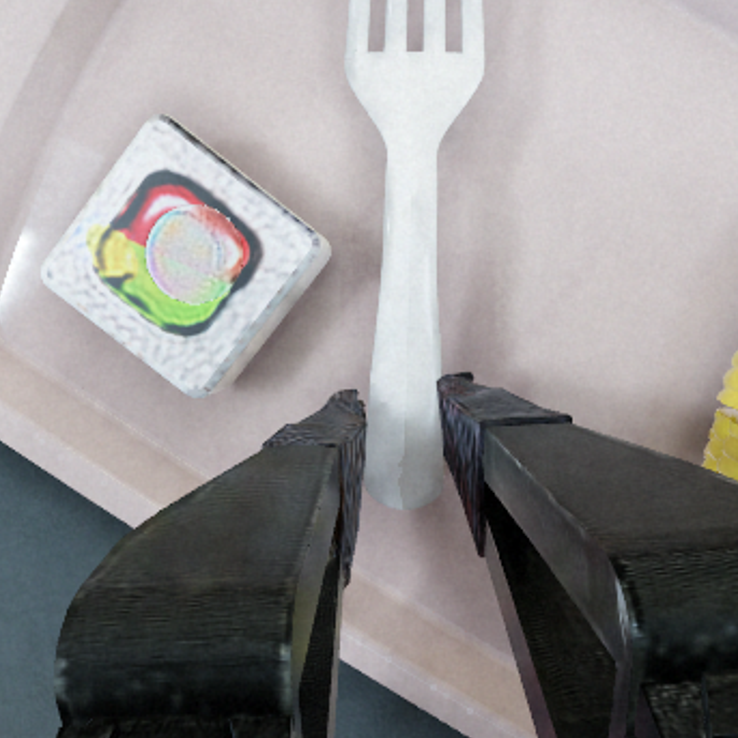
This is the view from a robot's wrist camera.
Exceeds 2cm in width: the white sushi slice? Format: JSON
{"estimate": true}
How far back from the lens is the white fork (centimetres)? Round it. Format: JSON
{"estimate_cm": 15}
